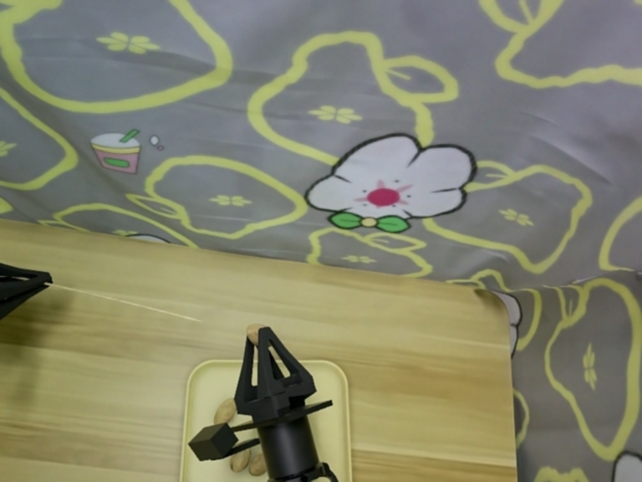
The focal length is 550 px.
Depth estimate for the spot at pixel column 117, row 317, please. Use m.
=> The depth is 0.778 m.
Which object, the spot at pixel column 471, row 291 or the spot at pixel column 149, row 432, has more distance to the camera?
=> My answer is the spot at pixel column 471, row 291.
Find the distance between the spot at pixel column 318, row 285 and the camera. Use m.
=> Maybe 0.834 m.
At what distance from the camera does the spot at pixel column 496, row 390 appear? Use m.
=> Close to 0.800 m.
How far is it from the spot at pixel column 471, row 291 over to the spot at pixel column 105, row 262? Use m.
=> About 0.561 m apart.
Depth estimate for the spot at pixel column 105, row 262, please. Use m.
=> It's roughly 0.809 m from the lens.
Camera-to-spot at pixel column 191, row 286 range? Use m.
=> I'd estimate 0.810 m.
how far between the spot at pixel column 149, row 432 and the spot at pixel column 117, row 317
Use m.
=> It comes to 0.167 m.
